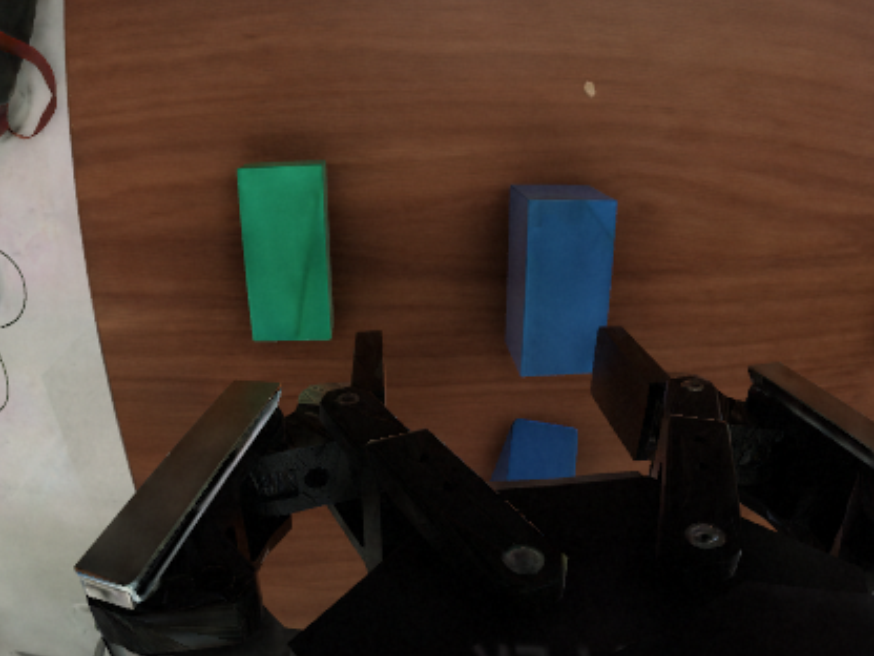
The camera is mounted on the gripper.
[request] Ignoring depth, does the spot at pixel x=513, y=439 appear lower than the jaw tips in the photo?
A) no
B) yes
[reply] B
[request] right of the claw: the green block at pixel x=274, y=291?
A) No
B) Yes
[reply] A
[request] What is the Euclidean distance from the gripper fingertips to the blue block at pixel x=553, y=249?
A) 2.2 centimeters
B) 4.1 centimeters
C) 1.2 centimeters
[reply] B
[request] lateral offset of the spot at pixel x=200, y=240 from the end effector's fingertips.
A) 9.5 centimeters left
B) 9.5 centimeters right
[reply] A
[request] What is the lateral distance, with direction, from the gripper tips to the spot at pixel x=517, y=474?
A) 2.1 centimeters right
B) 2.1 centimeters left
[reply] A
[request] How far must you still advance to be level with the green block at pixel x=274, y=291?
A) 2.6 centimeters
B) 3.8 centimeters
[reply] B
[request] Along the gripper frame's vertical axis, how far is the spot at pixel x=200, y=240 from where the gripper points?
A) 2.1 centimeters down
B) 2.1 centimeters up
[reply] B
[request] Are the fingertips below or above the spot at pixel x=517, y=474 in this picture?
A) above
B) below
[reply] A
